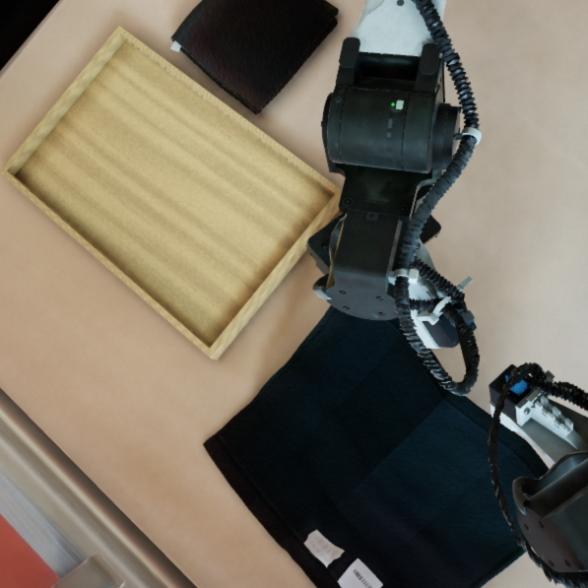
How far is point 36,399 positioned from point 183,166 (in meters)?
0.346

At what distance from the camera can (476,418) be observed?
0.693m

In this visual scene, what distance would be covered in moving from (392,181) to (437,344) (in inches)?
6.90

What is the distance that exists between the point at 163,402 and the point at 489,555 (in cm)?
40.9

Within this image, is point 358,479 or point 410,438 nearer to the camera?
point 410,438

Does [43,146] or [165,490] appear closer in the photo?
[165,490]

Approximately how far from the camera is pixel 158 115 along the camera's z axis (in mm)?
980

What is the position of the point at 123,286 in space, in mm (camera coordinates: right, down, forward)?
(-215, -10, 954)

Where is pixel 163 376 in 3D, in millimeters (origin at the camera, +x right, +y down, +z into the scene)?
(-158, 101, 919)

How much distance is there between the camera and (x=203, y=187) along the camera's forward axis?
946mm

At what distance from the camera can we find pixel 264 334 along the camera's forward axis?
0.901m

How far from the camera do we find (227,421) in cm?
89.1

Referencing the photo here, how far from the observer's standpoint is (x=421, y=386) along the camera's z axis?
2.376 ft

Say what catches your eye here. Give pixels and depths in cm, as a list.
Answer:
- folded black towel (258, 26): 95.7 cm
- wooden tray wall (101, 55): 99.7 cm

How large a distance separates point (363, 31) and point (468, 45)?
47.1 cm

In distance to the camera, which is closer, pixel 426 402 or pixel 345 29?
pixel 426 402

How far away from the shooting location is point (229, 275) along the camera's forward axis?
3.007 ft

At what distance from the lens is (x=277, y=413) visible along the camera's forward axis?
2.832ft
